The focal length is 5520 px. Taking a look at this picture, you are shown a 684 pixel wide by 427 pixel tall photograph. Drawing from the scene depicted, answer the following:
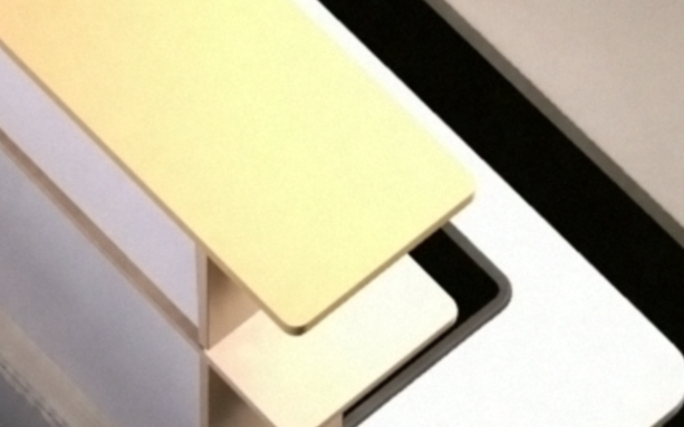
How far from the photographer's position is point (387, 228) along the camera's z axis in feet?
9.092

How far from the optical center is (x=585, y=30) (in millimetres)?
3436

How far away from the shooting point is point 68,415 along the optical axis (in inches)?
124.70

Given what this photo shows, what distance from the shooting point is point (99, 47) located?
2.821 meters

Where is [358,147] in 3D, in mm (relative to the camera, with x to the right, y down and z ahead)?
(8, -33, 2793)

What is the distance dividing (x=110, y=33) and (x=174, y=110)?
0.056m

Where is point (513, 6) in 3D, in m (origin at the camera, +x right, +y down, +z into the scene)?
(0.107, -0.129, 3.444)

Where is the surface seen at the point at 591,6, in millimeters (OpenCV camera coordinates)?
(156, -129, 3444)

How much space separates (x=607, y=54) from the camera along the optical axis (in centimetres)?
342.7

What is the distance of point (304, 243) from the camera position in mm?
2767

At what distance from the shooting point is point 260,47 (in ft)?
9.256

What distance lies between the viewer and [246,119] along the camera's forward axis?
2801 millimetres

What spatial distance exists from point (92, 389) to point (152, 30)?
1.262 ft

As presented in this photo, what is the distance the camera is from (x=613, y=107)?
3409 millimetres
